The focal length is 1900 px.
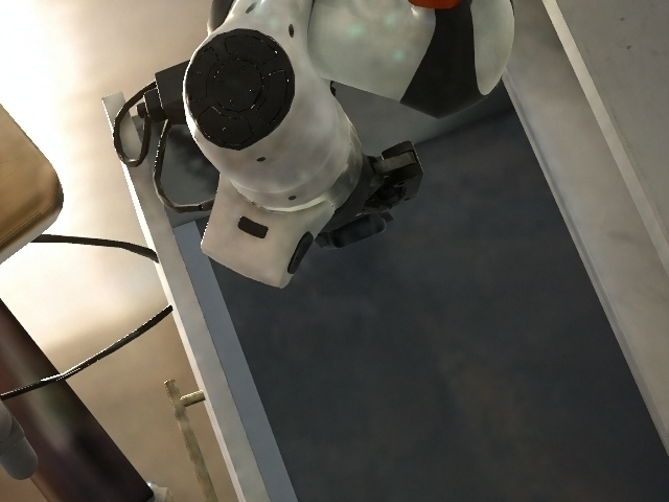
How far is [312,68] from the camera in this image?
115.9cm

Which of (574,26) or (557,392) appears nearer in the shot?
(574,26)

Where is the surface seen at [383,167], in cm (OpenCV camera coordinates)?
(3.5, -6.0, 136.1)

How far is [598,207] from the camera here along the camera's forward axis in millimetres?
1347

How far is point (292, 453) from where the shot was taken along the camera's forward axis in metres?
1.57

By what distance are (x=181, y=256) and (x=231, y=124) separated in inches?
10.27

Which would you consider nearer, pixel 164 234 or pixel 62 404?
pixel 164 234

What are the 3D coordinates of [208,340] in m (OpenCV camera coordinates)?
(-0.090, 0.064, 1.350)

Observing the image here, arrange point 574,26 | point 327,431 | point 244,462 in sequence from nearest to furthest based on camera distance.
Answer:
1. point 574,26
2. point 244,462
3. point 327,431

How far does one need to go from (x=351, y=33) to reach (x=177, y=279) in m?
0.28

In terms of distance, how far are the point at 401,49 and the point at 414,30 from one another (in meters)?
0.02

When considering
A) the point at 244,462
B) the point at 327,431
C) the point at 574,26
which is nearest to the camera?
the point at 574,26

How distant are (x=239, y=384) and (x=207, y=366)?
0.25 metres

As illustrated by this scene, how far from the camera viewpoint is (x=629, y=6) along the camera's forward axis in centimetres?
118.7

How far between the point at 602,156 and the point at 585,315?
28.0cm

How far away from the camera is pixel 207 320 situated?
5.290ft

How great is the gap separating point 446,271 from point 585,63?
1.555 feet

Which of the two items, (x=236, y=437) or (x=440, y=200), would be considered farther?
(x=440, y=200)

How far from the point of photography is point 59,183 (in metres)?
1.04

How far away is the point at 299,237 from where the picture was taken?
4.111 ft

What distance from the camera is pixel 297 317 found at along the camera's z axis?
1.61m

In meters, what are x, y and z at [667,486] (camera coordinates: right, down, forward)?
(0.274, 0.194, 1.561)

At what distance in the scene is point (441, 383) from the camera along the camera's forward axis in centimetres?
159.2
